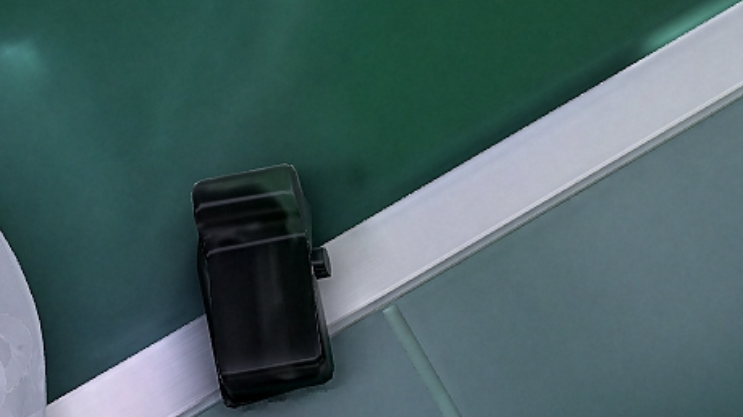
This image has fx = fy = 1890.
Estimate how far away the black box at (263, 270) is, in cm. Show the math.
True size ≈ 11.1 cm
Endpoints: (245, 171), (287, 392)
Size in the image = √((287 − 245)² + (392 − 171)²) = 225 px
Depth = focal length × true size ÷ size in the image = 1890 × 11.1 ÷ 225 = 93.2 cm
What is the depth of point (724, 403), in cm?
91.0
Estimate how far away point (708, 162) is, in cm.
94.4
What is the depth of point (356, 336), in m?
0.947
